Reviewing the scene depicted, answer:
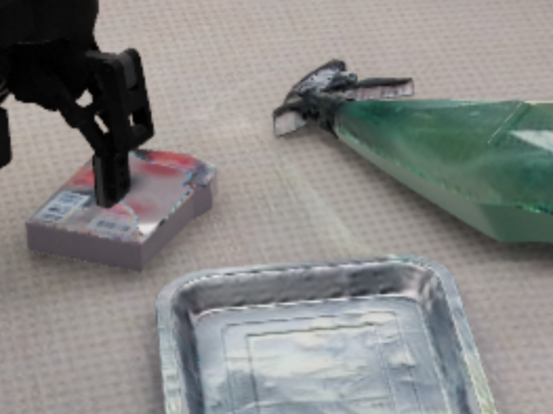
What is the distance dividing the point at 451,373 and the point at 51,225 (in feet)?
0.977

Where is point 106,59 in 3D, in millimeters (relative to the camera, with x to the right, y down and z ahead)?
(-101, -87, 1343)

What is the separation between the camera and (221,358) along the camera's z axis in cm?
136.6

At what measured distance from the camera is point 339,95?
5.250 ft

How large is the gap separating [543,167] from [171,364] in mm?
270

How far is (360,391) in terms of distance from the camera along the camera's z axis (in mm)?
1328

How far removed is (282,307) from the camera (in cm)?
141.3

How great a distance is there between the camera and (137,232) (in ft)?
4.779

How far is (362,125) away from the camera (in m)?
1.556

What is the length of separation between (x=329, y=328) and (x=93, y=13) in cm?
24.0

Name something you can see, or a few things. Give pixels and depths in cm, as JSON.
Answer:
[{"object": "silver tray", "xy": [396, 370], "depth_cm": 134.5}, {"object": "small rectangular package", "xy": [160, 198], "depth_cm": 149.4}]

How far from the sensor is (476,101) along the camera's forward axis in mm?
1482

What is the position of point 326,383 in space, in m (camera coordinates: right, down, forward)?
(0.030, 0.105, 1.338)

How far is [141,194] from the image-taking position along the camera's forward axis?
1500 millimetres

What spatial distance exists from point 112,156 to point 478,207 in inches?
9.47
